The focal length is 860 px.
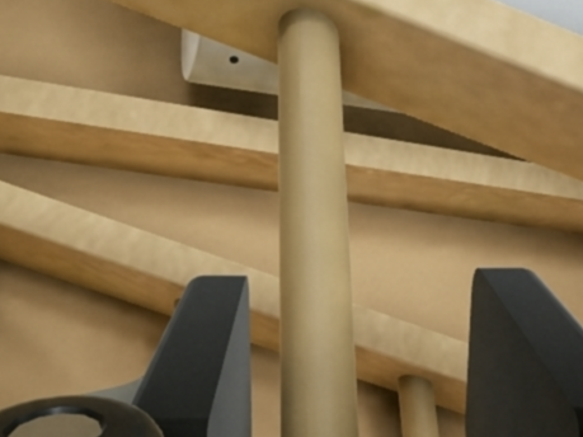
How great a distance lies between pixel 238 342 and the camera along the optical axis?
0.08 m

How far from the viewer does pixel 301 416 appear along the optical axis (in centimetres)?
8.9

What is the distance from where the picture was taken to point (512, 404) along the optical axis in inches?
2.84

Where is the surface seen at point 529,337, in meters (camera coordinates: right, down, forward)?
(0.019, 0.009, 0.068)

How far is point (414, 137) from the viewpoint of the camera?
0.26 meters

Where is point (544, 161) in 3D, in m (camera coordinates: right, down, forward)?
(0.038, -0.009, 0.130)

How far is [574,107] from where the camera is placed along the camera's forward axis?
0.391 feet

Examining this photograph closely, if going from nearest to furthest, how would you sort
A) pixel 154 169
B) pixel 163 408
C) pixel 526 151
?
pixel 163 408 < pixel 526 151 < pixel 154 169

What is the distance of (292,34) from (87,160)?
4.62 inches

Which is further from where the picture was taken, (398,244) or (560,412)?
(398,244)

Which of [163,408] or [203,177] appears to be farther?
[203,177]

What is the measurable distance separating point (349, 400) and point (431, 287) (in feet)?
0.47

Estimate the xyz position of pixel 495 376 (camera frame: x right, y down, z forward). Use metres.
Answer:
(0.019, 0.015, 0.079)

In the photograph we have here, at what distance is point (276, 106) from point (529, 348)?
0.613 ft

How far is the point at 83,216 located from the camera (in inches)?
7.64

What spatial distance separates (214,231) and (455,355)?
6.8 cm

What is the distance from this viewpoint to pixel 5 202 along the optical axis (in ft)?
0.63

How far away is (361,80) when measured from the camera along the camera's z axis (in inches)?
4.92

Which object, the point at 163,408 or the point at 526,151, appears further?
the point at 526,151

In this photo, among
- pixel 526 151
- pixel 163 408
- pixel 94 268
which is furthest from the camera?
pixel 94 268

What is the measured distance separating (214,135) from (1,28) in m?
0.07

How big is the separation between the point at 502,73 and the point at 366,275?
0.12 metres

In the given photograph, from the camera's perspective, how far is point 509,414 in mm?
73
